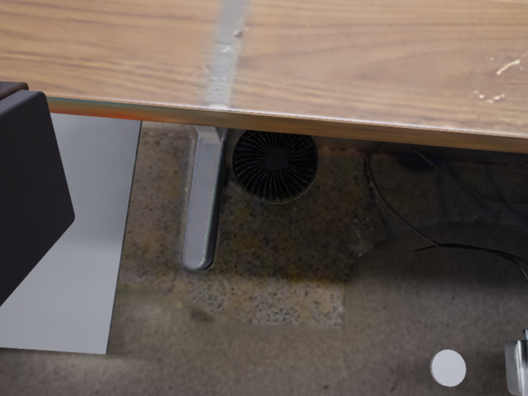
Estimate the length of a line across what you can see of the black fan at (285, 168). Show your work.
Actual size ~ 20.4 cm
Endpoints: (232, 164), (317, 171)
Size in the image = sqrt((317 - 232)**2 + (171 - 164)**2) = 85 px
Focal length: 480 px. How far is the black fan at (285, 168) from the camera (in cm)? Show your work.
Depth = focal length * actual size / size in the image = 480 * 20.4 / 85 = 115.2 cm
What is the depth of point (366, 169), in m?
1.236
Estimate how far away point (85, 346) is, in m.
0.772
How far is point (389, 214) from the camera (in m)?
1.198
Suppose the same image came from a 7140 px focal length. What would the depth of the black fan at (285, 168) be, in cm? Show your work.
Depth = focal length * actual size / size in the image = 7140 * 20.4 / 85 = 1713.6 cm
